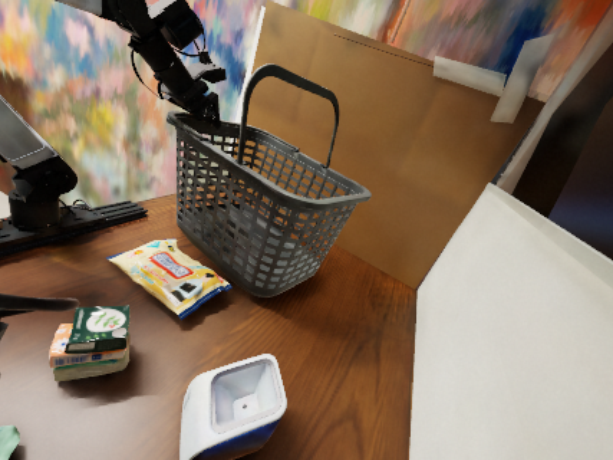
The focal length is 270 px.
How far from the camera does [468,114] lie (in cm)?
66.9

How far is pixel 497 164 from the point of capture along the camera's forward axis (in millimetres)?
666

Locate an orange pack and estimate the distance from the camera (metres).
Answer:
(53, 354), 0.345 metres

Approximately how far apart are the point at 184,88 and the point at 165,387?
0.552 meters

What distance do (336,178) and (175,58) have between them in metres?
0.413

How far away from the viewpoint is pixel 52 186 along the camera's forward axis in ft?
1.657

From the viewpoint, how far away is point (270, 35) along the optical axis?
0.862 meters

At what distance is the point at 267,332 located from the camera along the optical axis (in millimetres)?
532

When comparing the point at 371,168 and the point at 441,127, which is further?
the point at 371,168

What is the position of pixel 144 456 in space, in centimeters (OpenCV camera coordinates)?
(-18.4, 26.1, 32.8)

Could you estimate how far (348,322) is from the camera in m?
0.626

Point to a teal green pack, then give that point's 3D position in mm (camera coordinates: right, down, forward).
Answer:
(109, 367), at (-259, 183, 384)

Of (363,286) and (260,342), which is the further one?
(363,286)

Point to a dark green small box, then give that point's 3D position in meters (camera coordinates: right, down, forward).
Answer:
[112, 328], at (-0.248, 0.128, 0.373)

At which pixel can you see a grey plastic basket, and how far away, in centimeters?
(274, 262), 52.7 centimeters

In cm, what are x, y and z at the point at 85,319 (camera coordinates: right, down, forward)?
(-28.2, 11.6, 37.5)

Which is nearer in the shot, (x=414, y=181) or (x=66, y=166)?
(x=66, y=166)

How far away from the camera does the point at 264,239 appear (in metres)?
0.507

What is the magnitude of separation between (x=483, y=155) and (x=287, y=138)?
0.598 metres

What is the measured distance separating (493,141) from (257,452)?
31.97 inches

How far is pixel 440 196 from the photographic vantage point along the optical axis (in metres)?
0.752
